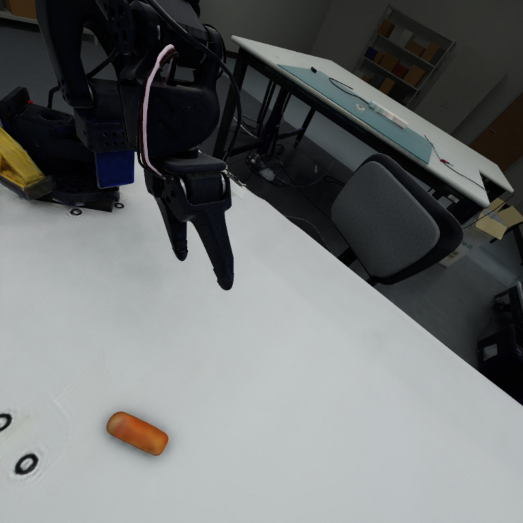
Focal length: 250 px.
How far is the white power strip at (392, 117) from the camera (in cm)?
146.6
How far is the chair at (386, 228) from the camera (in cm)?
103.6
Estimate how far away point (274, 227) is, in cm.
41.2
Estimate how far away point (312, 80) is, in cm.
137.4
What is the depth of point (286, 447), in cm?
21.9
